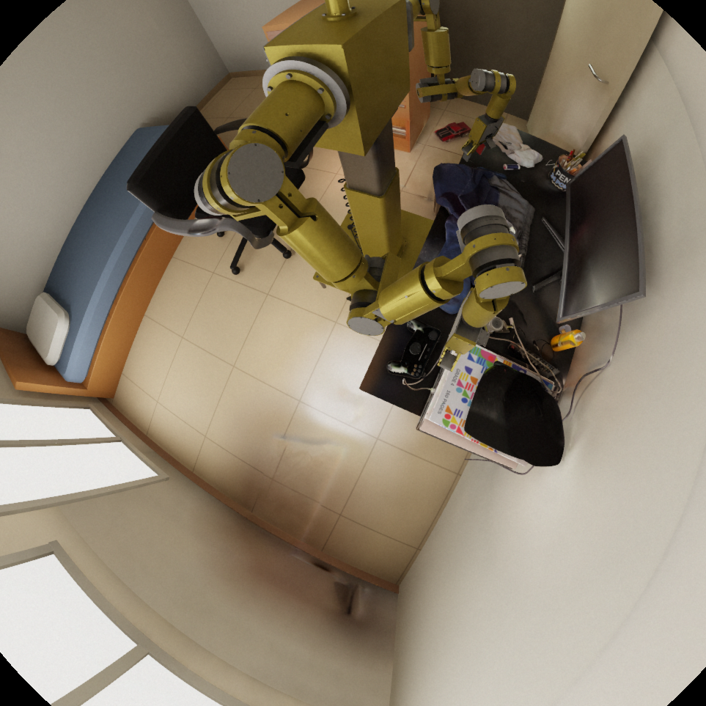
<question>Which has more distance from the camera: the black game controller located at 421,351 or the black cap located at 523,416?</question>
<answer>The black game controller.</answer>
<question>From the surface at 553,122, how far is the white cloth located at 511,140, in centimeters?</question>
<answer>About 86.2cm.</answer>
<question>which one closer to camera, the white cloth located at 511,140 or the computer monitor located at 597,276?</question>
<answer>The computer monitor.</answer>
